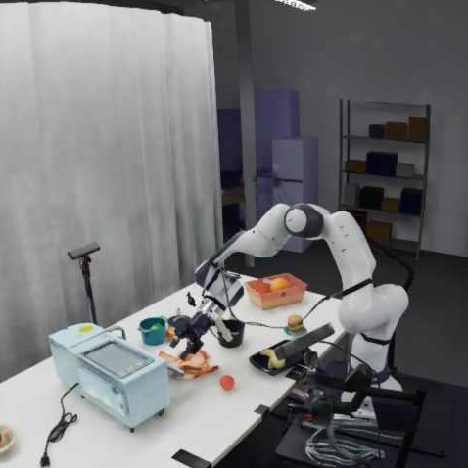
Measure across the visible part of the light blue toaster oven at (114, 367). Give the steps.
True size ≈ 24.5 cm
Endpoints: (91, 400), (132, 343)
Size in pixels = √((132 − 91)² + (400 − 343)²) = 70 px
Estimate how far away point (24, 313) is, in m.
1.933
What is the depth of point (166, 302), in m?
2.323
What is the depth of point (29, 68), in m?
1.598
